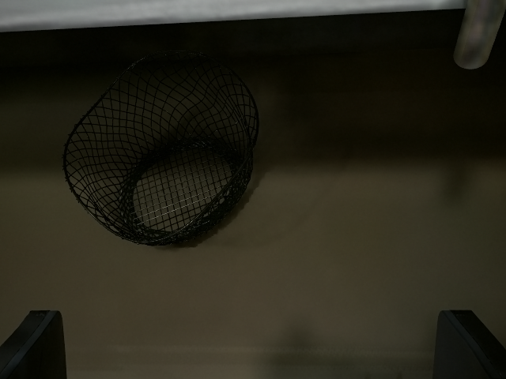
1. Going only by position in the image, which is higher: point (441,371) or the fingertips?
In the image, the fingertips appear higher than point (441,371).
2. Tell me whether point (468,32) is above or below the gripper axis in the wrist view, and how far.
Point (468,32) is 0.076 m up.
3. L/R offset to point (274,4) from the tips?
0.009 m to the right or so.
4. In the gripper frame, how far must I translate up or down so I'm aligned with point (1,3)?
The up/down move of the end effector in its own frame that lines it up with point (1,3) is 0.089 m up.
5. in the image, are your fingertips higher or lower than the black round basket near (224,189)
The fingertips are lower in the image.
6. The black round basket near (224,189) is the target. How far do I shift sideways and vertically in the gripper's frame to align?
It's 0.025 m to the left and 0.047 m down.
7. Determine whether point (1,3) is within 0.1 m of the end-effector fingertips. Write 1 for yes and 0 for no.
0
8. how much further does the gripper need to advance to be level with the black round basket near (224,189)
Approximately 0.432 m.
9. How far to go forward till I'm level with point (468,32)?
Around 0.057 m to go.
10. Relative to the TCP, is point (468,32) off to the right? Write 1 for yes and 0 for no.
1
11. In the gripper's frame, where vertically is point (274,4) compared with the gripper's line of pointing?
Target offset 0.088 m up.
